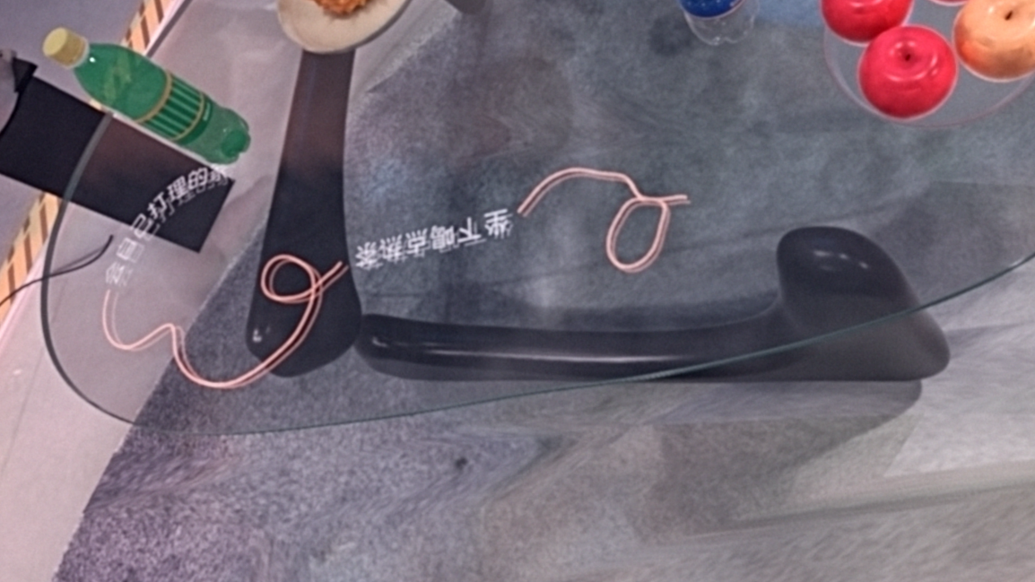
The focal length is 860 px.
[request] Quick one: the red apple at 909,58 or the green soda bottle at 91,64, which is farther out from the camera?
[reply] The green soda bottle
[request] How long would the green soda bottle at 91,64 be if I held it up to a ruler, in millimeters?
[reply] 225 millimetres
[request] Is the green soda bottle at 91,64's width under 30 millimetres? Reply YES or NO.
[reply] NO
